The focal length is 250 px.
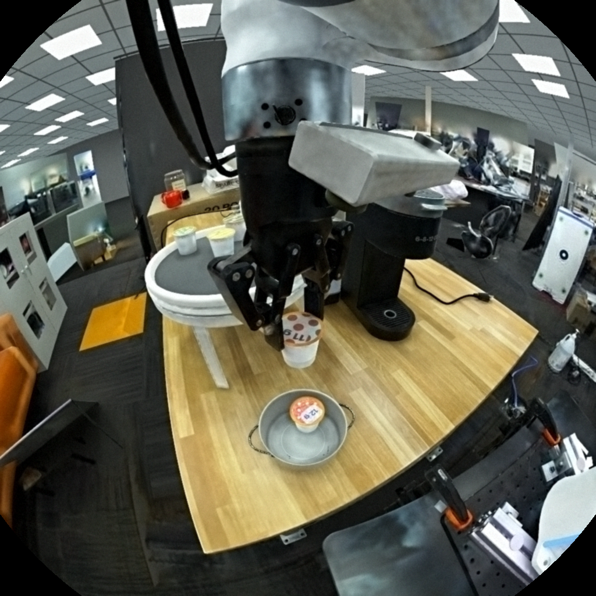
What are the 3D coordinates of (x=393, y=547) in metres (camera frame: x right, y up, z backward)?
(0.120, -0.314, -0.192)

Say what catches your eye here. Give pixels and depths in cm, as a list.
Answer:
- coffee pod [306, 344]: 23.0 cm
- silver pot [321, 445]: 33.7 cm
- drip tray [382, 314]: 54.9 cm

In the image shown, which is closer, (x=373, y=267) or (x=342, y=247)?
(x=342, y=247)

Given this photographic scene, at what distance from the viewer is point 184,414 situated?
377 millimetres

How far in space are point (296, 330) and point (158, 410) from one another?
127.8 centimetres

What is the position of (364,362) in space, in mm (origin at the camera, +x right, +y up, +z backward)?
(129, -127, -473)

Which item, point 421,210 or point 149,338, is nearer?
point 421,210

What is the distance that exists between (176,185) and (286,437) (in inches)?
70.23

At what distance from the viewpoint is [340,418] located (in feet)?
1.110

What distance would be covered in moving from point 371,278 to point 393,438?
0.331 meters

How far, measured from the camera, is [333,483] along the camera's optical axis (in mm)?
286

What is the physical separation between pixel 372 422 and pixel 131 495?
3.780 feet

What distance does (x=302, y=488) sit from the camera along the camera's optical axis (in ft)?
0.927

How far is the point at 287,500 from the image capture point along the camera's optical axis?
0.877 ft

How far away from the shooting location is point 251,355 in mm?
496

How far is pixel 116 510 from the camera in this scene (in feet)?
2.069

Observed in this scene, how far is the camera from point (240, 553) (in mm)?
585

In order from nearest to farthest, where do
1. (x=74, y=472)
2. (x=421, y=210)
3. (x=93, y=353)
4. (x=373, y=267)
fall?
(x=421, y=210)
(x=373, y=267)
(x=74, y=472)
(x=93, y=353)
